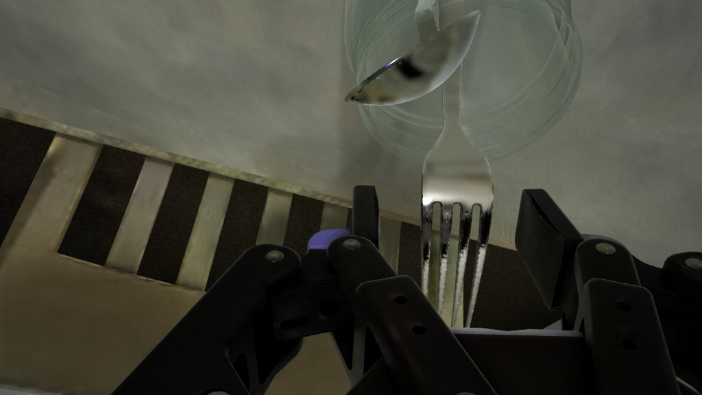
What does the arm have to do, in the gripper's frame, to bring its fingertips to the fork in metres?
right 0.002 m, up 0.009 m, forward 0.006 m

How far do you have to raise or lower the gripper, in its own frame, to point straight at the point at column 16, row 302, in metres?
down 0.153 m

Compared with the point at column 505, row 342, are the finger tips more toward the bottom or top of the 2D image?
top

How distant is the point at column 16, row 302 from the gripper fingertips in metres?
0.352 m

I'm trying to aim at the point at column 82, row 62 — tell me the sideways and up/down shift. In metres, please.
left 0.198 m, up 0.019 m

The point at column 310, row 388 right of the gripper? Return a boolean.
false

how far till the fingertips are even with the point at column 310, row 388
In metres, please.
0.185 m

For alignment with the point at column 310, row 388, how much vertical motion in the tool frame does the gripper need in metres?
down 0.269 m

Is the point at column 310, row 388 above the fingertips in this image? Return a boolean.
false

